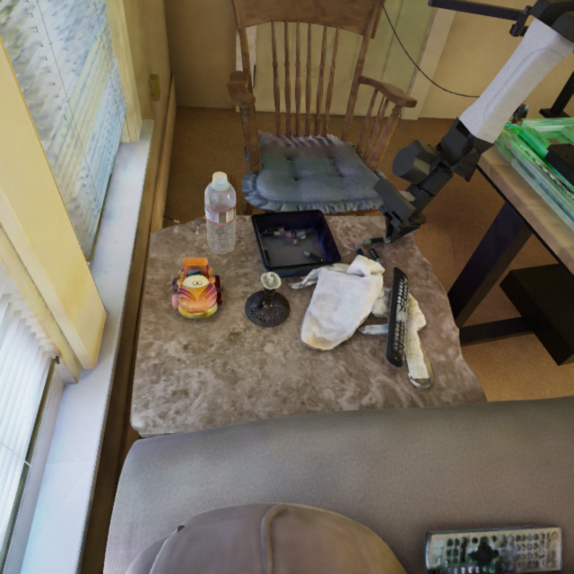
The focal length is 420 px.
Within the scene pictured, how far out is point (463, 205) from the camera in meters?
2.09

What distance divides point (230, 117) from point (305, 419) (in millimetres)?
2162

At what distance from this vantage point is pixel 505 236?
100.9 centimetres

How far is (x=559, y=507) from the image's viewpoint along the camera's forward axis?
543 mm

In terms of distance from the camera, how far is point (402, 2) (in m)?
2.10

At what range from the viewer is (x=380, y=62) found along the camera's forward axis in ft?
7.61

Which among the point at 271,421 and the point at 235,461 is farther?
the point at 271,421

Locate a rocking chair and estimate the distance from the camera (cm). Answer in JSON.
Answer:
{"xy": [364, 22], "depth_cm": 136.1}

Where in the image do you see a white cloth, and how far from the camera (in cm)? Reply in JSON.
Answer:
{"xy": [327, 316], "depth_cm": 82.8}

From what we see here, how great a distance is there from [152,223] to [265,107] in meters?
1.27

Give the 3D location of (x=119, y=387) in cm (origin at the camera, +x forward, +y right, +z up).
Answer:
(108.1, -43.5, -26.0)

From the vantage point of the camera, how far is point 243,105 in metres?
1.12

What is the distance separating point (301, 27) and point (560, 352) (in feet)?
6.29

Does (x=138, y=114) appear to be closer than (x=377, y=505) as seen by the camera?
No

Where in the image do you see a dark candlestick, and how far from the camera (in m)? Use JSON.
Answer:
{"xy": [262, 307], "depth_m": 0.842}

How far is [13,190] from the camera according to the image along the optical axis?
48.3 cm

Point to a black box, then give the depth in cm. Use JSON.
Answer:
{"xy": [286, 261], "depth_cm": 93.9}

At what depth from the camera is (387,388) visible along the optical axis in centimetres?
77.4

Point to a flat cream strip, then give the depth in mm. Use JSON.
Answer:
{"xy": [413, 342], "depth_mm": 838}

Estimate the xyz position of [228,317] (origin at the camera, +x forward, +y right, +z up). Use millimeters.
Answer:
(836, -118, -62)

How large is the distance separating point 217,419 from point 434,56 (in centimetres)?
238.3

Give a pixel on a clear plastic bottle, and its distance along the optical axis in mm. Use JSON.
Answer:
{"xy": [226, 220], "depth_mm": 858}

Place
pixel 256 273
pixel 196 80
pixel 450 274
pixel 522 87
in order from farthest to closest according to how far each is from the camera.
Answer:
pixel 196 80 > pixel 450 274 > pixel 256 273 > pixel 522 87
